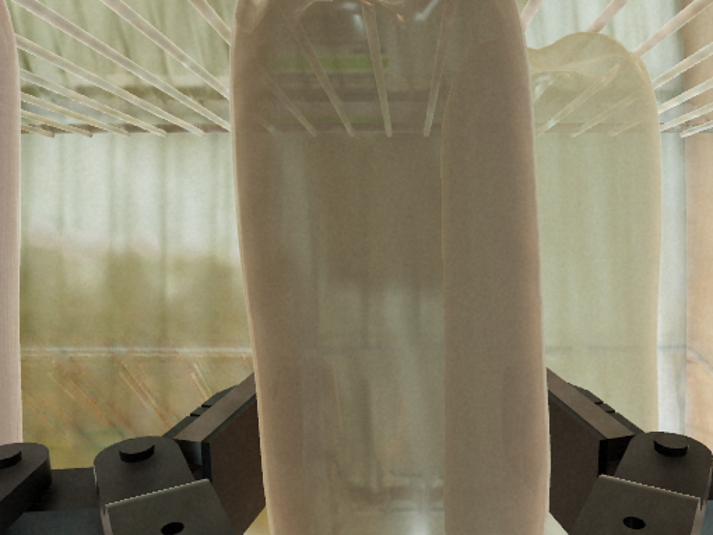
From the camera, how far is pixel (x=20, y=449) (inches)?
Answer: About 4.4 inches
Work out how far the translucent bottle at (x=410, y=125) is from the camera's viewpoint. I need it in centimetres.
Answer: About 9.7 centimetres
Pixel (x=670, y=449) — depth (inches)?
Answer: About 4.0 inches
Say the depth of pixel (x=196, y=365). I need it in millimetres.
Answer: About 475 millimetres
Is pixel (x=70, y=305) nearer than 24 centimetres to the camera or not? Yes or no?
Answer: No
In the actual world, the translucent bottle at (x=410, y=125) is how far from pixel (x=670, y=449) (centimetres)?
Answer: About 6.1 centimetres
